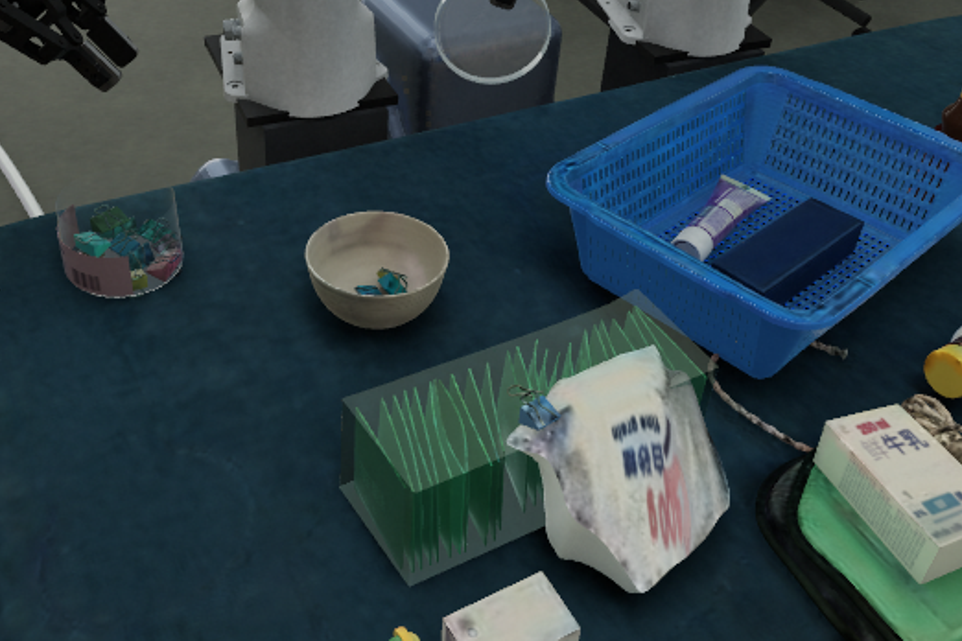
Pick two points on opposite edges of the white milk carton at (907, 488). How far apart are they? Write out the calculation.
True size ≈ 7.5 cm
Endpoints: (869, 527), (947, 450)
Apparent size = sqrt((947 - 869)^2 + (527 - 450)^2) = 110 px
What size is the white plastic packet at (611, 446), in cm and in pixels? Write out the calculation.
True size ≈ 13.9 cm
Endpoints: (583, 372), (662, 576)
Apparent size = sqrt((662 - 583)^2 + (576 - 372)^2) = 219 px
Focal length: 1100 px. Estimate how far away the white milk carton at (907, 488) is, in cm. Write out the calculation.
Depth = focal length * true size / apparent size = 1100 * 7.5 / 110 = 75.0 cm
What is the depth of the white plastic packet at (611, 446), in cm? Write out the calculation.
Depth = focal length * true size / apparent size = 1100 * 13.9 / 219 = 69.8 cm
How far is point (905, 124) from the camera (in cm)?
102.1
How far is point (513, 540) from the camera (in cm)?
74.5
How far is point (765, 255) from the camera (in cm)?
95.2
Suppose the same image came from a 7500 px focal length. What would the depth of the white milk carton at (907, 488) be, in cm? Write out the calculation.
Depth = focal length * true size / apparent size = 7500 * 7.5 / 110 = 511.4 cm
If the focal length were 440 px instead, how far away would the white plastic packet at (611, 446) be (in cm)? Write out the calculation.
Depth = focal length * true size / apparent size = 440 * 13.9 / 219 = 27.9 cm
